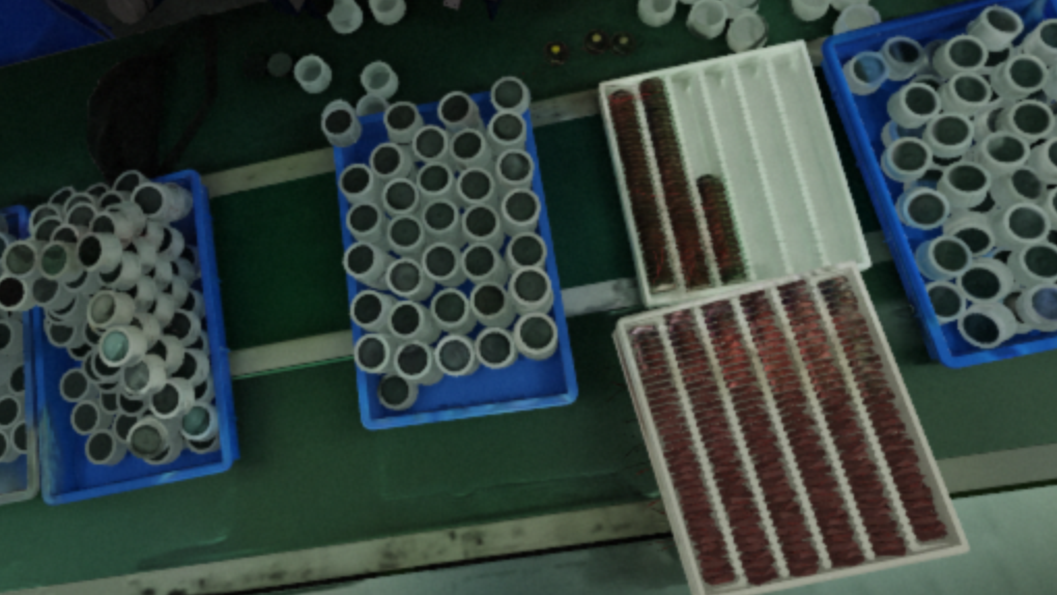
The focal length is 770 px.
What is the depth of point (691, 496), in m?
1.087
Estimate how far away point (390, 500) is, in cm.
132.8
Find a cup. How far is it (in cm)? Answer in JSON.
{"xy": [1045, 258], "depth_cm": 114.8}
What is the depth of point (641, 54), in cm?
142.6
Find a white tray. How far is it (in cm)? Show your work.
Location: (790, 150)
Endpoints: (619, 200), (837, 153)
Span in pixels = sqrt((837 - 619)^2 + (200 - 153)^2) = 223 px
Physical span ≈ 35.6 cm
Depth = focal length * physical span / span in pixels = 770 * 35.6 / 223 = 122.9 cm
